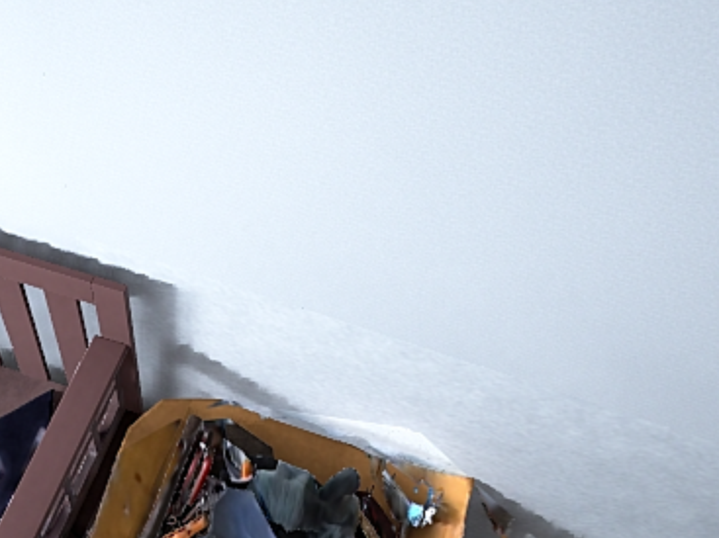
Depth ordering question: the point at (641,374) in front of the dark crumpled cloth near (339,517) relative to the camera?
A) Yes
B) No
A)
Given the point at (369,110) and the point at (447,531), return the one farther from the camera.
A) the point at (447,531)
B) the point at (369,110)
A)
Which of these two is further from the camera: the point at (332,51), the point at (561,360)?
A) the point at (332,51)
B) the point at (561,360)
B)
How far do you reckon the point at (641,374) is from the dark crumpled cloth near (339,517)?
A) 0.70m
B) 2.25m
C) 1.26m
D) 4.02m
A)
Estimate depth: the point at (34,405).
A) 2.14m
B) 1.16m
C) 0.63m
A)
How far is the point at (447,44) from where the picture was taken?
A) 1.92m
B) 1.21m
B)
